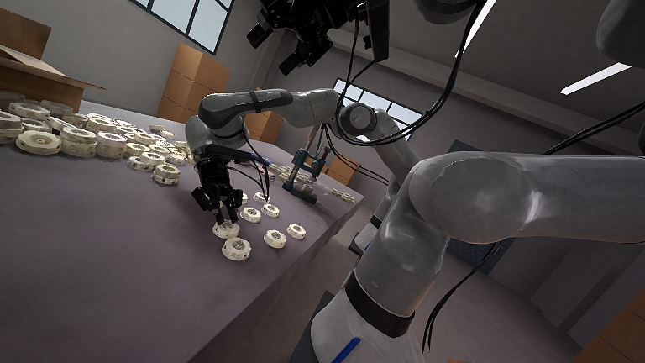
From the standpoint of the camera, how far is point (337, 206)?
1278 millimetres

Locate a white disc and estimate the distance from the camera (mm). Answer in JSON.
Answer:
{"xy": [223, 232], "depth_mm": 513}

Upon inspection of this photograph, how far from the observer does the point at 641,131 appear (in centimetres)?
30.3

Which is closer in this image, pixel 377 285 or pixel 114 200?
pixel 377 285

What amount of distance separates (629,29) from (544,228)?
0.221m

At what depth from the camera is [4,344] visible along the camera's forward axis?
0.212m

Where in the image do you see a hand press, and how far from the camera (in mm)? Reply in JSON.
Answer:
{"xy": [288, 184], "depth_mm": 1085}

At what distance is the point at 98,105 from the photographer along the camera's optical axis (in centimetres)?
93.4

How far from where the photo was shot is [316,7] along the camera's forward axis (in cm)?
29.1

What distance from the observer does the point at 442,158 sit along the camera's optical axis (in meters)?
0.250

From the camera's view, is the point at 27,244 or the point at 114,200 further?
the point at 114,200

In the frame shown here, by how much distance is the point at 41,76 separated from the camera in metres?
0.616

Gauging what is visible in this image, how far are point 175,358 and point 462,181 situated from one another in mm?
407

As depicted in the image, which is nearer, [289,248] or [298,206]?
[289,248]

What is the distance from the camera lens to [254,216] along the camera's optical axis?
65.1 centimetres

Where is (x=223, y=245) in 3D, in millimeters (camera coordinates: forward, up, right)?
(487, -153, -235)

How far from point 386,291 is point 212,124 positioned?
21.64 inches

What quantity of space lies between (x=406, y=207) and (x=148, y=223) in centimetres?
53.6

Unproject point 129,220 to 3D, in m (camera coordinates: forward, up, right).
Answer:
(0.430, -0.082, -0.406)
